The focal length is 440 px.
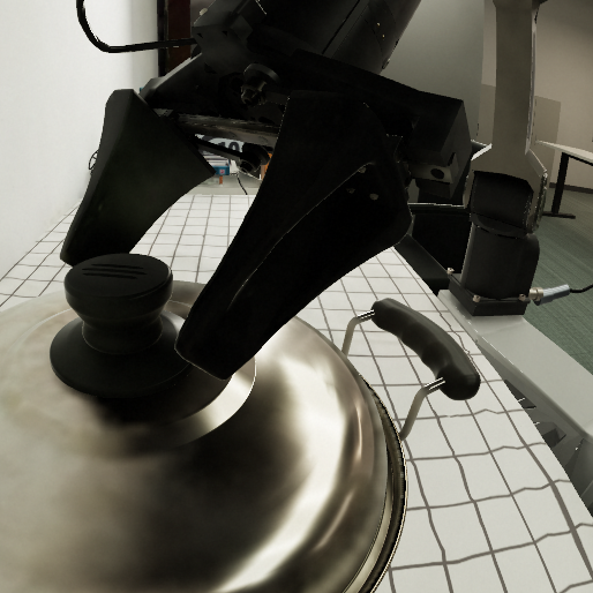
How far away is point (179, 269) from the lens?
23.48 inches

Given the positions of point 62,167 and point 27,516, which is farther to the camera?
point 62,167

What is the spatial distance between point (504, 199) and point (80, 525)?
0.511 metres

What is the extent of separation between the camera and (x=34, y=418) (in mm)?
113

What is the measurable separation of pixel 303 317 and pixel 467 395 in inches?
13.29

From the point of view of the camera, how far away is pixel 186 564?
9.3 cm

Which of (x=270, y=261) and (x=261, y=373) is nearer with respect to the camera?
(x=270, y=261)

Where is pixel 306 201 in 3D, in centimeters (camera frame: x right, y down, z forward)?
(0.3, -2.2, 10.2)

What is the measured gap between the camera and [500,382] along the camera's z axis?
437 mm

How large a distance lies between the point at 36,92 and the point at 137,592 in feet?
2.476

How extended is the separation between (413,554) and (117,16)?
153.0cm

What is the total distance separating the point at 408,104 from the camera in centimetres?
10.8

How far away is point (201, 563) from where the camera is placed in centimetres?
9.4

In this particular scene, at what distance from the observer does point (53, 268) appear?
560 mm

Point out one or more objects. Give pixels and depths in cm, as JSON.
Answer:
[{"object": "silver pot", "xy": [433, 347], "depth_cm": 20.4}]

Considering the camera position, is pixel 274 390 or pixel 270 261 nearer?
pixel 270 261

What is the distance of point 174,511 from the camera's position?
0.102 metres

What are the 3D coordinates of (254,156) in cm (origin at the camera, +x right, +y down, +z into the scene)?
(-1.5, -5.5, 16.9)
